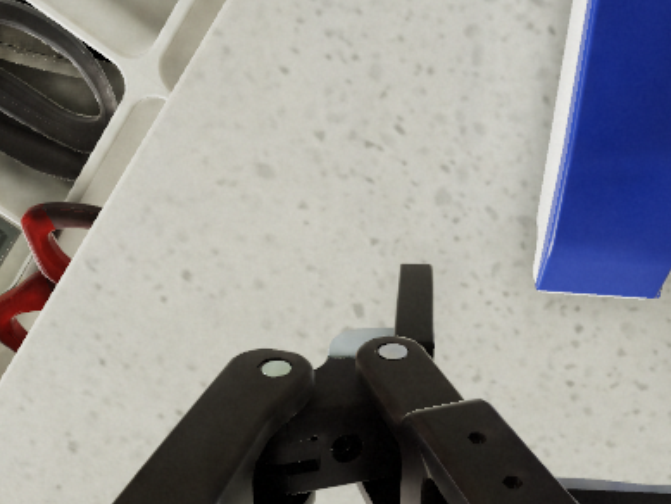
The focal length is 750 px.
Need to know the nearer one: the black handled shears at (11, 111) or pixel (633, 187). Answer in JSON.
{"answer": "pixel (633, 187)"}
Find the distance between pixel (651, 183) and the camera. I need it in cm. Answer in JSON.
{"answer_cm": 16.8}
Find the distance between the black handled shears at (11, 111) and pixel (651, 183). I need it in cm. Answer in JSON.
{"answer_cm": 29.2}
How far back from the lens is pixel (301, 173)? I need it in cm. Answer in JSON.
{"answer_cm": 21.2}
